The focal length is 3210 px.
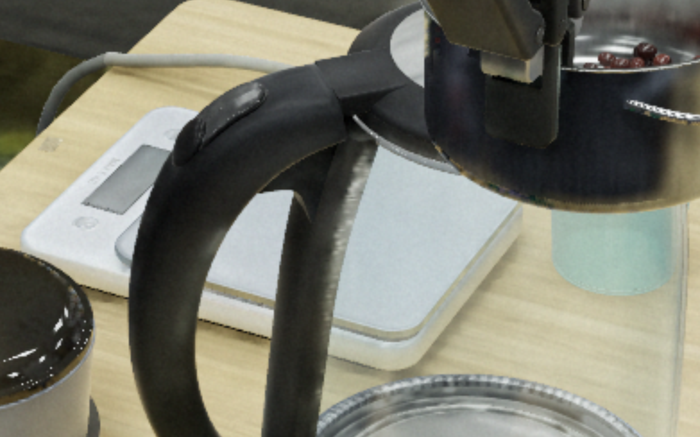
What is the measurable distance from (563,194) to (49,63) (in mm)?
1719

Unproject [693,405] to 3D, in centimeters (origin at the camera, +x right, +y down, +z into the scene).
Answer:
(15.2, 8.3, 141.4)

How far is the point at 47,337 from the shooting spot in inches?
51.37

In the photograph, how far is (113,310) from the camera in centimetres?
146.1

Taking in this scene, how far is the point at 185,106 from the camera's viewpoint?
5.328 feet

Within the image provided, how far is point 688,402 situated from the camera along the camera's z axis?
4.646ft

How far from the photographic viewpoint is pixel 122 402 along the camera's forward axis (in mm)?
1399

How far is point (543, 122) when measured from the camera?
984mm

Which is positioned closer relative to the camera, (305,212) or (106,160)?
(305,212)

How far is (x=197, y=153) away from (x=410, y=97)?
8.0 centimetres

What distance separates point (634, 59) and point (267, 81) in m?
0.160

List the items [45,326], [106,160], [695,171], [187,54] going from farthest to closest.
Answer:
[187,54] → [106,160] → [45,326] → [695,171]

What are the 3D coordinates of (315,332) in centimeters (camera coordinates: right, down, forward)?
(-1.3, 4.3, 120.9)

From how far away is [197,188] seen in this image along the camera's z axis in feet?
3.824

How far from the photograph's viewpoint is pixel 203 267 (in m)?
1.184

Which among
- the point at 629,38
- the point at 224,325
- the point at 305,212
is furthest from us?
the point at 224,325

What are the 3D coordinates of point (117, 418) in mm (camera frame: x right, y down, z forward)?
(-101, 86, 1389)

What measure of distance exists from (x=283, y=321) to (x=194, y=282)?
0.172 ft

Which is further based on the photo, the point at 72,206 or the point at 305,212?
the point at 72,206

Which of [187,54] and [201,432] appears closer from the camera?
[201,432]

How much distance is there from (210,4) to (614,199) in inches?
29.10

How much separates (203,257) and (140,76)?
0.479m

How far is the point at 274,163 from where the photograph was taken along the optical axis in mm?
1168
